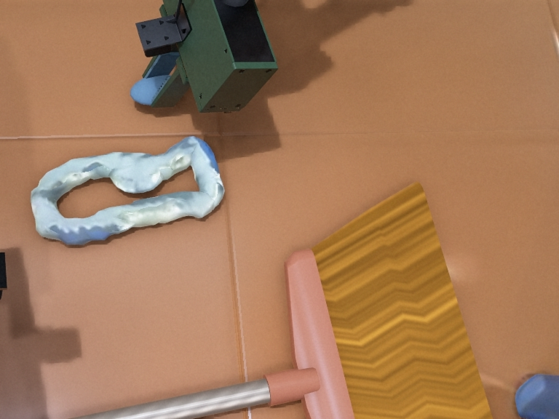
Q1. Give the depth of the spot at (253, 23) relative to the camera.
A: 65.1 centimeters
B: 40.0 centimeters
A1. A

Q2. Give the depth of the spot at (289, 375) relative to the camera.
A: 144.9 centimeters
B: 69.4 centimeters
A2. B

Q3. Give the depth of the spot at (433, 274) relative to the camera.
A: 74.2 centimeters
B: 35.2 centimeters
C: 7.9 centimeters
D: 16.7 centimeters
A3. A

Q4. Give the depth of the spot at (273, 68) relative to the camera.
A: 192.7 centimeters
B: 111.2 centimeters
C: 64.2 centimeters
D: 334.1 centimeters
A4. C

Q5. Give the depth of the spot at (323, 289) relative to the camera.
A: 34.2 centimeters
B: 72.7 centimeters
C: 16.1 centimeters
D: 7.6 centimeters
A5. B

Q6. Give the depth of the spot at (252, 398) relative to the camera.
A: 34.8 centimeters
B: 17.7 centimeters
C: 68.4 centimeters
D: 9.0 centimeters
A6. C

